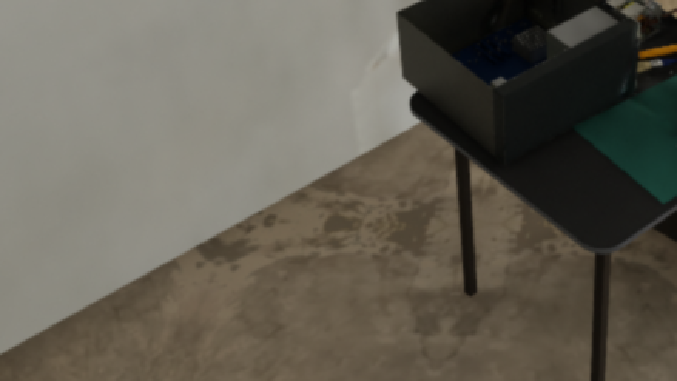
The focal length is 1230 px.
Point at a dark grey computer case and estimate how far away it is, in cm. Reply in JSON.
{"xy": [537, 56], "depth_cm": 304.7}
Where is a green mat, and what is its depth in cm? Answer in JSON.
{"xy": [650, 138], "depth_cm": 282.0}
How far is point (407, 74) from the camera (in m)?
3.047
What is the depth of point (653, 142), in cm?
280.7
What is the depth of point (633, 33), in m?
2.815
